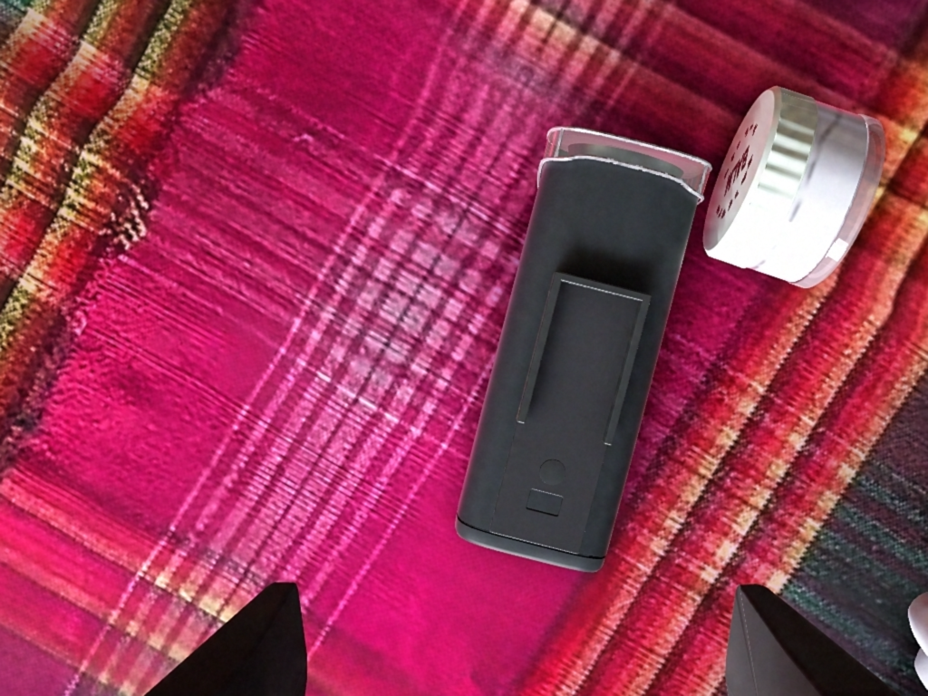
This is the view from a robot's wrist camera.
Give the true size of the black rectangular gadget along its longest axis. 0.066 m
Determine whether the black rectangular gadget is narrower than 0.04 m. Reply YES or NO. YES
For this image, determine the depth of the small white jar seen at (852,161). 0.135 m
